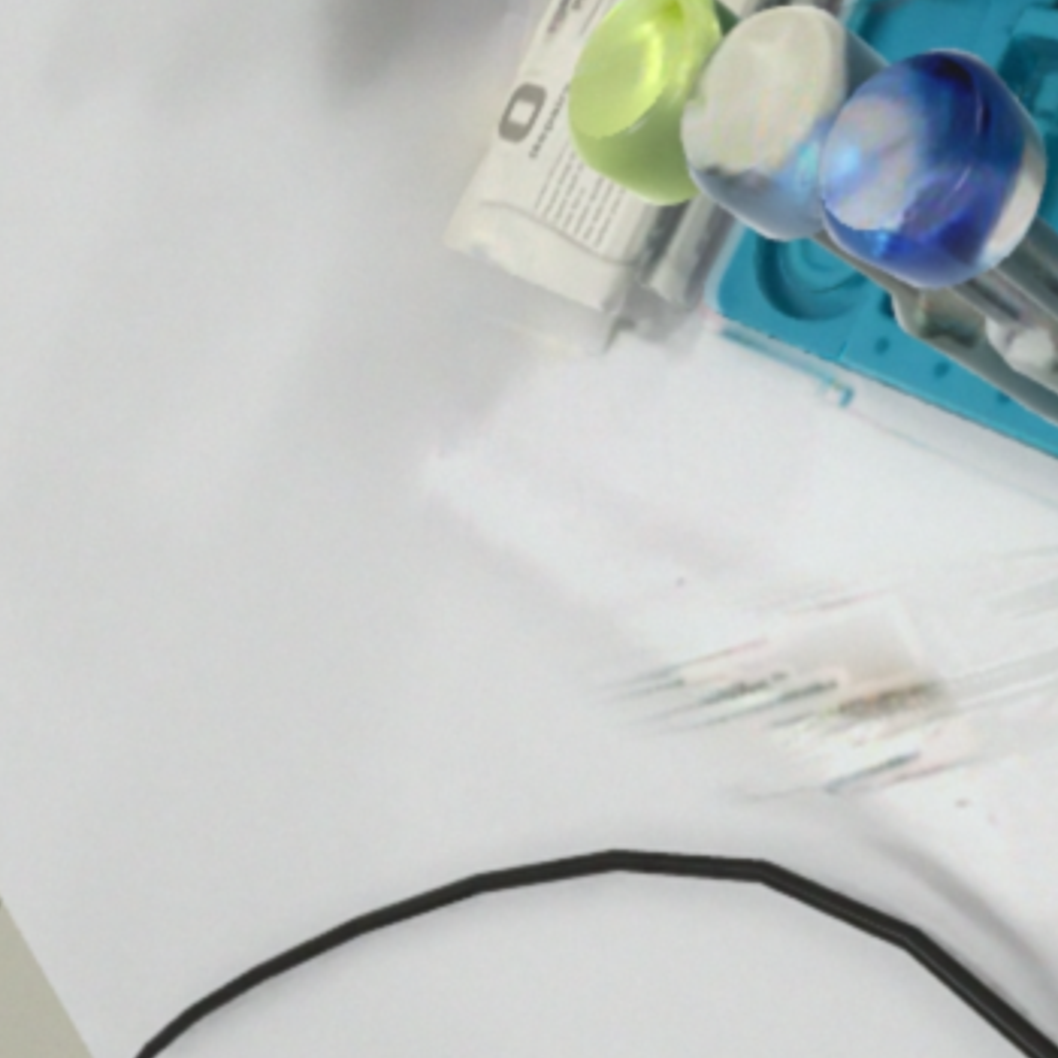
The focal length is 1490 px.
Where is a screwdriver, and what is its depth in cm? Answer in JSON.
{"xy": [745, 167], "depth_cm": 11.6}
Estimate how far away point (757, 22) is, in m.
0.119
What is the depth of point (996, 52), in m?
0.276
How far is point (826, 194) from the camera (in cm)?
11.2
